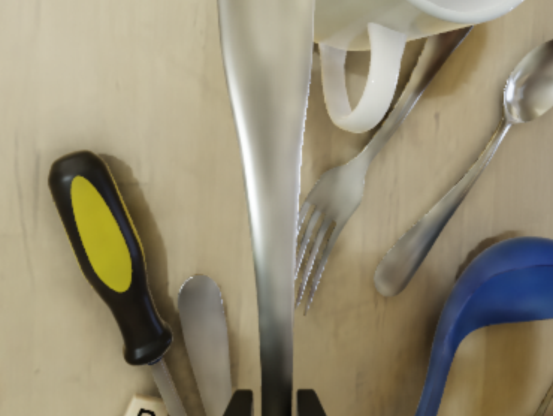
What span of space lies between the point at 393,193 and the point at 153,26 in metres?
0.158

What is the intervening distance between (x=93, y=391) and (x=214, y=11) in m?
0.187

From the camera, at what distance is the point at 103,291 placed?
0.608ft

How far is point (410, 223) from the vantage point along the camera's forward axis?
0.257m

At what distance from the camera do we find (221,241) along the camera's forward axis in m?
0.222

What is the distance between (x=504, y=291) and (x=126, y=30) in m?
0.270

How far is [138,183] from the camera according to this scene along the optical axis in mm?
202

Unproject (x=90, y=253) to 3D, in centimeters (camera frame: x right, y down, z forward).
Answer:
(-7.4, 1.6, 17.7)

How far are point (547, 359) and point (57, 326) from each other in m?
0.310

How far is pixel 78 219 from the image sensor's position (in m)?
0.173

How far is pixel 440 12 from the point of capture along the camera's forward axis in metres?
0.123

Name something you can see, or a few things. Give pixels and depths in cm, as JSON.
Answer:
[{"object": "screwdriver", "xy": [123, 273], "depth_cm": 18.4}, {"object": "metal spoon", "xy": [550, 63], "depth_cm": 25.5}]

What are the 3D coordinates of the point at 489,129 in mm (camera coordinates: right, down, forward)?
(134, -52, 263)

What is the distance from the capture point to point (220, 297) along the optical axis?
0.733 ft

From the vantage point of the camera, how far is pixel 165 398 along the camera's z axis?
215 millimetres
